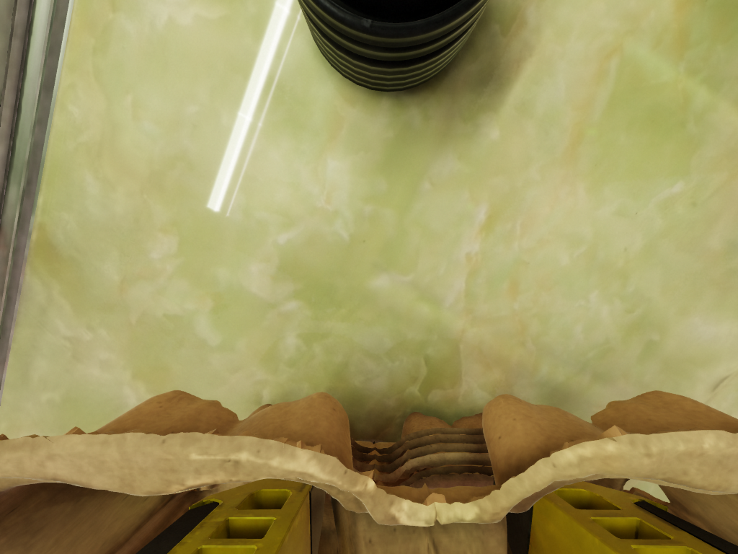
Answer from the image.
The stacked black lid at x=392, y=78 appears at a camera distance of 14.1 centimeters.
The estimated depth of the point at x=310, y=408 from the camera is 8.2 centimeters.
Of the two, the point at x=322, y=368 and the point at x=299, y=498, the one nearest the camera is the point at x=299, y=498.
Relative to the camera, the point at x=593, y=335 sits at a depth of 19.4 centimeters.
Seen from the camera, the point at x=64, y=179 lies at a depth of 17.5 centimeters.
Looking through the camera, the point at x=59, y=537 is about 7.2 centimeters away.
The camera is separated from the point at x=65, y=341 by 20.5 centimeters.
